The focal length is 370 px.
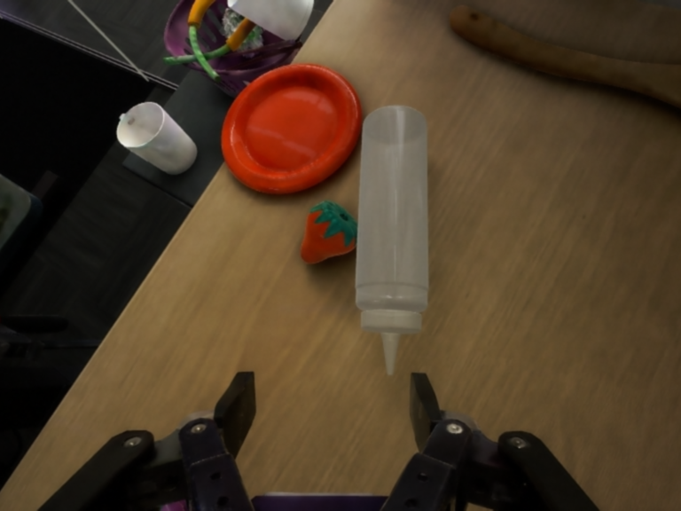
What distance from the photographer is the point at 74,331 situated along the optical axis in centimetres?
124.6

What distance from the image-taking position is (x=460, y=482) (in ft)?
0.381

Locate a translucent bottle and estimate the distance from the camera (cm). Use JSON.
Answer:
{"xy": [385, 199], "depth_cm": 25.1}

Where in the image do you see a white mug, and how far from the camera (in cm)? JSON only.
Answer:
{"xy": [169, 143], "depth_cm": 52.9}

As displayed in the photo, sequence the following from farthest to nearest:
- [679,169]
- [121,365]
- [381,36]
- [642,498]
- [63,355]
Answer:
[63,355] → [381,36] → [121,365] → [679,169] → [642,498]

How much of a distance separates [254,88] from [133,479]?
337 mm

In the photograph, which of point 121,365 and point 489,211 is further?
point 121,365

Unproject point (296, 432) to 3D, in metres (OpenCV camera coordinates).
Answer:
(-0.032, 0.129, 0.270)

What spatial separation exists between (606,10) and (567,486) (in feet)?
1.250

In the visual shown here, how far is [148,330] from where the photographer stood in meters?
0.322

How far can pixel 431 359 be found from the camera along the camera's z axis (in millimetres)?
263

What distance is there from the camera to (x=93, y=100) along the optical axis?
155.0 cm

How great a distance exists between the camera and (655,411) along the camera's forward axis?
0.225 meters

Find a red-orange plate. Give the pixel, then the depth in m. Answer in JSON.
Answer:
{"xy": [283, 140], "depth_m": 0.343}

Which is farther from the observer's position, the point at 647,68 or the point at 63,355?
the point at 63,355

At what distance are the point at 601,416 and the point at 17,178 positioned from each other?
2002mm

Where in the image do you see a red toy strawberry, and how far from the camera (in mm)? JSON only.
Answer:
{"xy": [322, 242], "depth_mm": 267}

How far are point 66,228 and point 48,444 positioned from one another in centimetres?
134.5

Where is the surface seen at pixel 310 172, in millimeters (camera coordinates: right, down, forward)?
(-25, -71, 316)

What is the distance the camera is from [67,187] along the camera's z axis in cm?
144.2

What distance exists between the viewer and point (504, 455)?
0.112 metres
